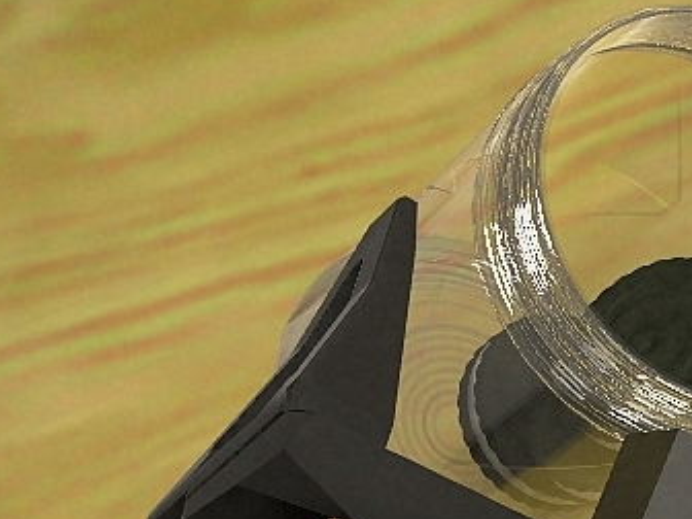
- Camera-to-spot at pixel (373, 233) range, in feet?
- 3.5 ft.
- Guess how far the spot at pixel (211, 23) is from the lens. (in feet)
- 4.2 ft.
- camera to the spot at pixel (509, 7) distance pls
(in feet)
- 4.1 ft.
